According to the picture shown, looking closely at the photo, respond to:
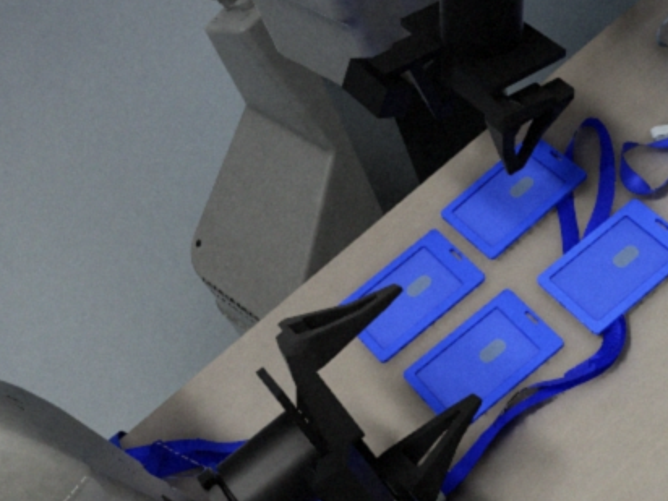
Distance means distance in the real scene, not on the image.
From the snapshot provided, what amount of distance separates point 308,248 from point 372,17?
1.586 feet

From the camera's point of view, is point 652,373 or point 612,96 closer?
point 652,373

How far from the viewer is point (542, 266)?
0.84m

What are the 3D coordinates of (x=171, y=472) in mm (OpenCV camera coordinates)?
(-127, 174, 833)

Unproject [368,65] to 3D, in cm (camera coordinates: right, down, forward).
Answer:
(2.3, -12.2, 69.0)

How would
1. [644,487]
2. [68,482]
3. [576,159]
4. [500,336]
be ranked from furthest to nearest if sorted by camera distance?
[576,159] > [500,336] > [644,487] > [68,482]

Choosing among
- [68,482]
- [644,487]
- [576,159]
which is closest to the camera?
[68,482]

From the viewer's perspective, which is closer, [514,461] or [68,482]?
[68,482]

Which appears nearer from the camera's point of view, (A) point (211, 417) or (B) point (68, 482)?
(B) point (68, 482)

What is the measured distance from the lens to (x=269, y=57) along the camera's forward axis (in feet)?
4.03

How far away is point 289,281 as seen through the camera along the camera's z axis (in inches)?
52.87

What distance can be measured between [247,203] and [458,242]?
56.6 centimetres

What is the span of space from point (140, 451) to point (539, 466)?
0.31 m

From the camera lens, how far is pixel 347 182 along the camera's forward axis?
4.376 ft

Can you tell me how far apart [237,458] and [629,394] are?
30.1 centimetres

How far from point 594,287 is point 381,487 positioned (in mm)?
307

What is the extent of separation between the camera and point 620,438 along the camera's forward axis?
0.74 metres

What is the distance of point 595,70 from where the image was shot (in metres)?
0.93

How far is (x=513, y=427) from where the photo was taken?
772 millimetres

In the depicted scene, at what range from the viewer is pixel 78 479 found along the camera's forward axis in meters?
0.55

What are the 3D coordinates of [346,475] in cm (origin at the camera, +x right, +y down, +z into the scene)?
(0.6, 11.7, 54.9)

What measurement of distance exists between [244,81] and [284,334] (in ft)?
2.43

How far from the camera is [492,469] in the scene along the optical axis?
76.0cm
